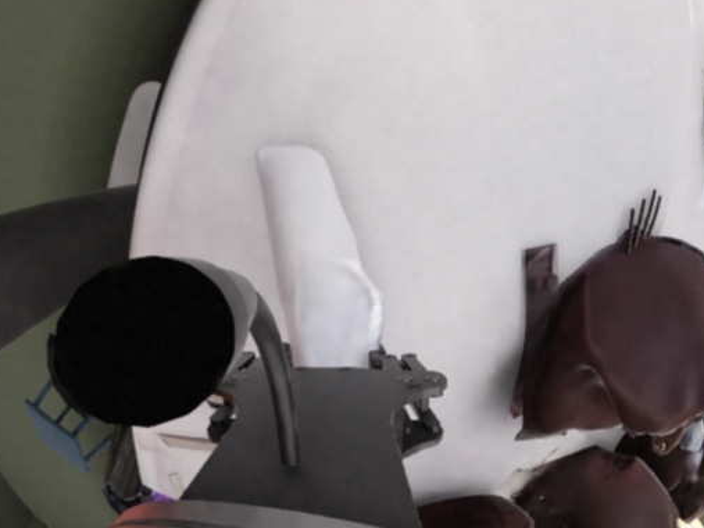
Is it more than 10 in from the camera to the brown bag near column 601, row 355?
no
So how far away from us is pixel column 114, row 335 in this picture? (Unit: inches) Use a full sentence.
Pixel column 114, row 335 appears at a camera distance of 0.6 in.
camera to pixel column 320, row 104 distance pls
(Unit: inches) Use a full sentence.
Looking through the camera, pixel column 320, row 104 is about 6.7 in away.
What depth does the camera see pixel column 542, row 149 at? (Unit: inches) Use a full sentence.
The camera sees pixel column 542, row 149 at a depth of 7.1 in.
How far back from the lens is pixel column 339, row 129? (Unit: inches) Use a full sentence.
Pixel column 339, row 129 is at a depth of 6.9 in.
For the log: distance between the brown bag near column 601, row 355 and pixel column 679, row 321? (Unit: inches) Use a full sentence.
A straight line from the brown bag near column 601, row 355 to pixel column 679, row 321 would be 3.5 in long.
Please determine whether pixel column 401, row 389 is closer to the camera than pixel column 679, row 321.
yes
